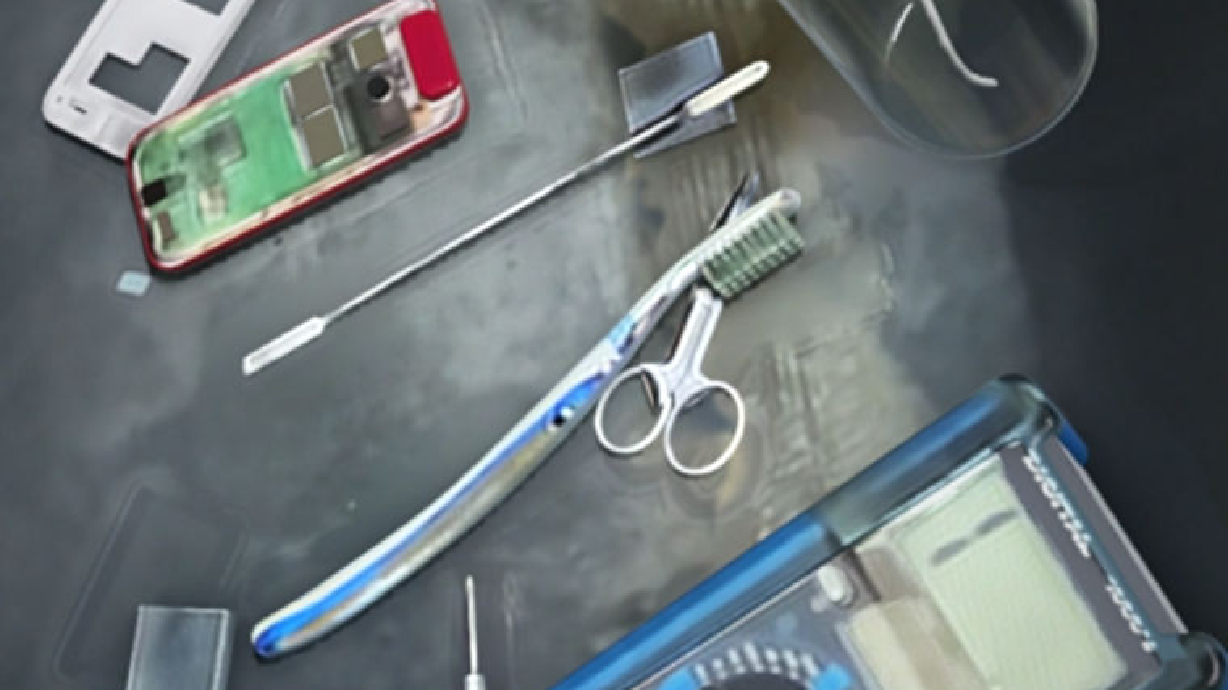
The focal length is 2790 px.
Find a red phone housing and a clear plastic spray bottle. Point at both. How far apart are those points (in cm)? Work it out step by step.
Red phone housing: pixel (323, 97), depth ~ 84.1 cm
Clear plastic spray bottle: pixel (947, 33), depth ~ 69.9 cm
Gap in the image plane ~ 18.2 cm
Depth gap = 84.1 - 69.9 = 14.2 cm
Total distance = sqrt(gap in the image plane**2 + depth gap**2) = sqrt(18.2**2 + 14.2**2) = 23.1 cm
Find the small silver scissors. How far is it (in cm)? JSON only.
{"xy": [684, 356], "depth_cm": 76.7}
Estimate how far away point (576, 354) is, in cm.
78.4
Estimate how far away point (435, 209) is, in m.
0.823
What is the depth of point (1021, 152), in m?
0.762
